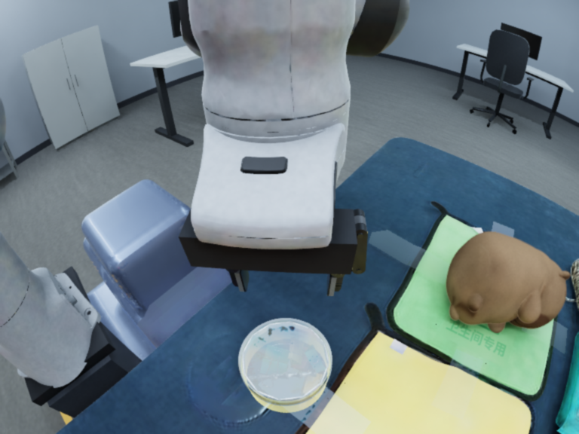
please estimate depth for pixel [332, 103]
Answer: It's roughly 0.139 meters from the lens.
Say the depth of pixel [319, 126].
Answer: Maybe 0.142 meters.
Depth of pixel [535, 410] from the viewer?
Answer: Its depth is about 0.245 meters.
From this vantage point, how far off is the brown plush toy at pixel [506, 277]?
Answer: I'd estimate 0.286 meters.
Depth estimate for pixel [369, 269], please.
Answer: 0.460 meters or so.
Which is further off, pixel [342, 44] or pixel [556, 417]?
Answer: The more distant is pixel [556, 417].
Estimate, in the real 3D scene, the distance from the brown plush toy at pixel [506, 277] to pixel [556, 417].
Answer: approx 0.254 meters
